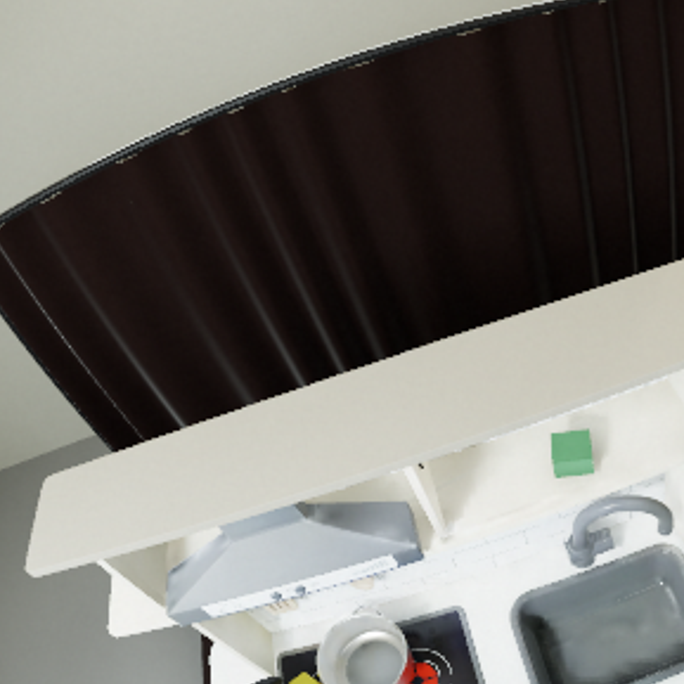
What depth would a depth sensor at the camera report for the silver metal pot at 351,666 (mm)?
around 774 mm
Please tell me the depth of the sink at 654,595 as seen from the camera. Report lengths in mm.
around 740 mm
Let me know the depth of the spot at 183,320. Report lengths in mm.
around 1434 mm
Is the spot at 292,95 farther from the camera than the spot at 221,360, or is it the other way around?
the spot at 221,360
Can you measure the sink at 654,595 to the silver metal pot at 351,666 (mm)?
around 421 mm
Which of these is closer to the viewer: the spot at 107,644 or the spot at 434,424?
the spot at 434,424
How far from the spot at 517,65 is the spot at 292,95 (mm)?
around 439 mm
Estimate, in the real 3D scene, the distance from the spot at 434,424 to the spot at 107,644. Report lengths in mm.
around 1547 mm
